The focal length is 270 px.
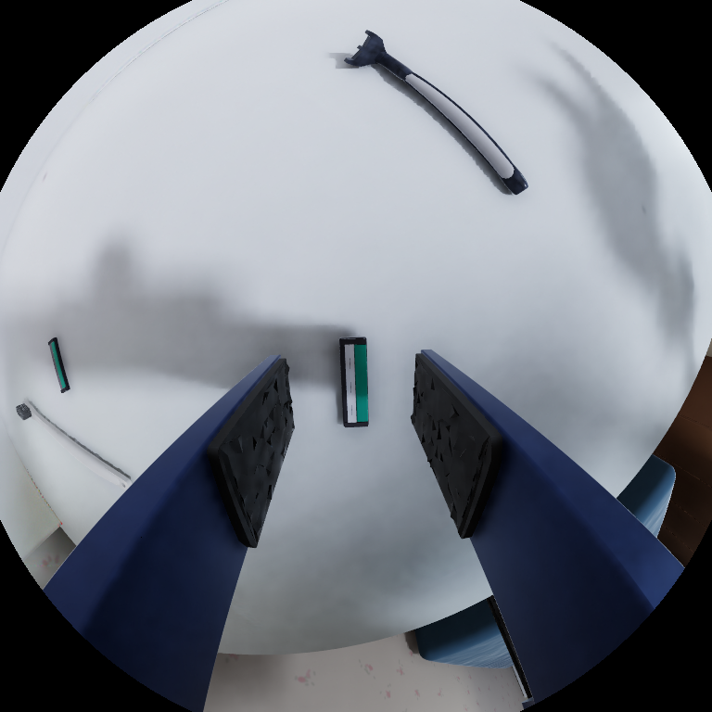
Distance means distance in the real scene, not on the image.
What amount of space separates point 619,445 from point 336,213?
25.0 centimetres

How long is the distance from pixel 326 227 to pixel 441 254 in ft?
0.161

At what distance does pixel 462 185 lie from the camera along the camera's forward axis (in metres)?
0.099

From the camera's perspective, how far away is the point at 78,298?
100 mm

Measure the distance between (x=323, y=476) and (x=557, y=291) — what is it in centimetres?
15.0

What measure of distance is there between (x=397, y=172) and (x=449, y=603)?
11.90 inches

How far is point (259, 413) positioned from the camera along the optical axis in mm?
54

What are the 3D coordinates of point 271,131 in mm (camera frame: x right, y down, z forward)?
(-40, -105, 91)

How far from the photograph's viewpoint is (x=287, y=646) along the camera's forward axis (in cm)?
17.0

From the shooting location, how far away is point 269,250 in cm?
10.3

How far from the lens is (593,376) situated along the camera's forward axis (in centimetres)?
11.7

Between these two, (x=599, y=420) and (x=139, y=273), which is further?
(x=599, y=420)

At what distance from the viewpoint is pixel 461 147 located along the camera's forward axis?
9.5cm

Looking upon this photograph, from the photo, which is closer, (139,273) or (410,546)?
(139,273)

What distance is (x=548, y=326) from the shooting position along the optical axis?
11.1cm

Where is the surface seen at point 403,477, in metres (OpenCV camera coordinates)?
(0.024, 0.060, 0.123)

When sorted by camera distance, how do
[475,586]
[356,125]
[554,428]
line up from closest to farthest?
[356,125] < [554,428] < [475,586]
